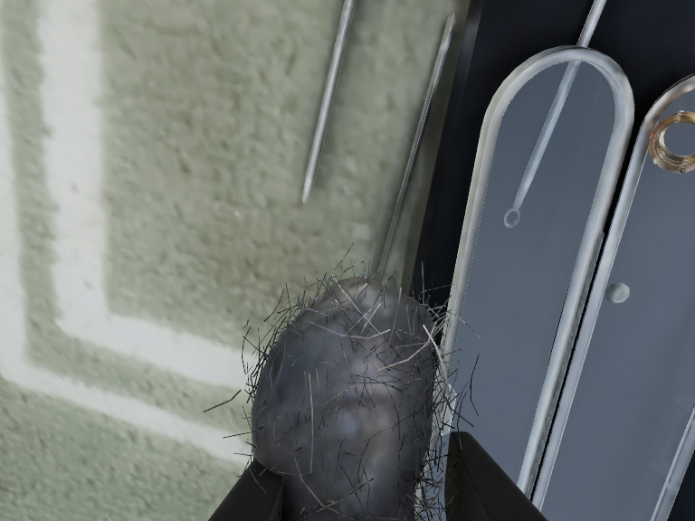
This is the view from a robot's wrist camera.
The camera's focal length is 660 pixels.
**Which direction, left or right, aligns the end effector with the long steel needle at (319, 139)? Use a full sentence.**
The lateral correction needed for the long steel needle at (319, 139) is to the left.

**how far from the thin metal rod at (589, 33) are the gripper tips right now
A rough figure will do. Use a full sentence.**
The gap between the jaw tips and the thin metal rod at (589, 33) is about 8 cm.

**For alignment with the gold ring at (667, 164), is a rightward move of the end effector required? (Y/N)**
Y.

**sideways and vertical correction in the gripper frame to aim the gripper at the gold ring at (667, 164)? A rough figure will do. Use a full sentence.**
It's 5 cm right and 4 cm up in the gripper's frame.

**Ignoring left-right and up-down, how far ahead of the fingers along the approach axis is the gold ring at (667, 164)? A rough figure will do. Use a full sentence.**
Counting only the direction the gripper points, the gold ring at (667, 164) is ahead of the jaw tips by 3 cm.

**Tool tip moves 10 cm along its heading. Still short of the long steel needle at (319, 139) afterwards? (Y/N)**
N.

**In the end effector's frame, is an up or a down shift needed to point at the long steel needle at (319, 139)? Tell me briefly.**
The gripper should go up.

